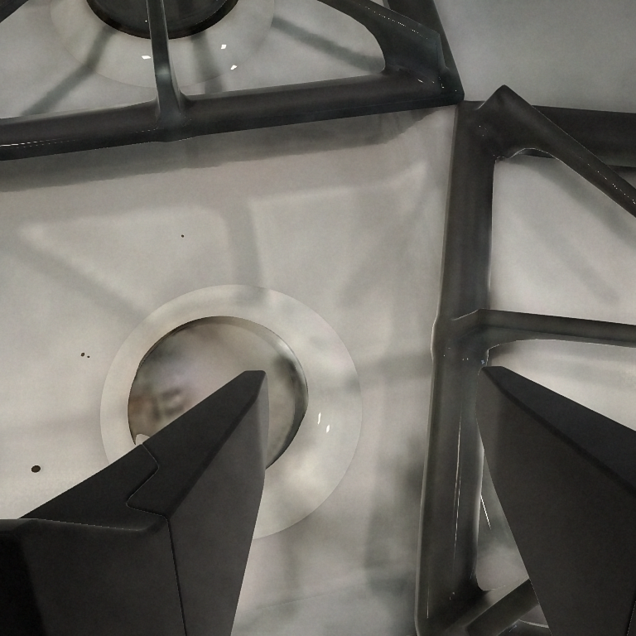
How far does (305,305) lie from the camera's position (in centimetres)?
26.3

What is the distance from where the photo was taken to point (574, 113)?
10.18 inches

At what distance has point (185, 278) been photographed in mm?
265

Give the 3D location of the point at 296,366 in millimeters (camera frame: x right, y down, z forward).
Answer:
(-9, 20, 241)

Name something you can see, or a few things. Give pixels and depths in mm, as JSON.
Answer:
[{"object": "stove grate", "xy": [450, 409], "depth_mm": 217}]

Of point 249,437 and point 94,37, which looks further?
point 94,37

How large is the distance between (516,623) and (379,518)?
0.061 meters

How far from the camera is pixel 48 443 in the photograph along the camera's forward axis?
0.782 ft

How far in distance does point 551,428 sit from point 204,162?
242 millimetres

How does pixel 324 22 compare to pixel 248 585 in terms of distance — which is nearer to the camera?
pixel 248 585

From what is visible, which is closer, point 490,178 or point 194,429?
point 194,429

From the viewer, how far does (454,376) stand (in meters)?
0.222

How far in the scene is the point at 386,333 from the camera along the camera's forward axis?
0.261m

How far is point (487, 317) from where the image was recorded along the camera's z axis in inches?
8.13

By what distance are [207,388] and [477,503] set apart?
111mm

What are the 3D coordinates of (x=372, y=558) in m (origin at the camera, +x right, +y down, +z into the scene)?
(0.021, 0.094, 0.230)

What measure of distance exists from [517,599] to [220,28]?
286 millimetres

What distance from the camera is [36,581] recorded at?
0.124 feet
